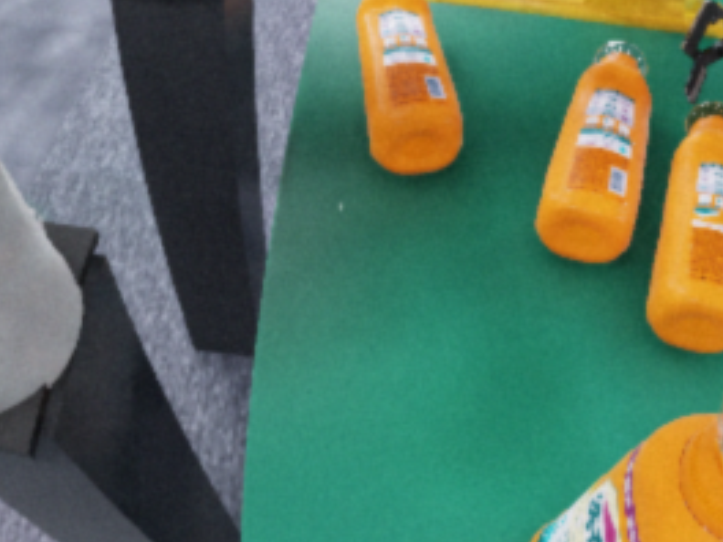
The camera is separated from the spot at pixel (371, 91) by 618 mm.
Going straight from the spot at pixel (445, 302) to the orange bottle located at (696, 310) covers 202 mm.
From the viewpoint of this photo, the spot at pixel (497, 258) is 584 mm away.
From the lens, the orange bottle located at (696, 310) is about 485 mm away.
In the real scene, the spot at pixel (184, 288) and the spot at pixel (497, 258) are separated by 726 mm, point to point.
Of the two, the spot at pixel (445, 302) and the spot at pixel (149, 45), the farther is the spot at pixel (149, 45).
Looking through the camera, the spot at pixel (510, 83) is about 728 mm away.
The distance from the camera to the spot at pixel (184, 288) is 1172 mm.
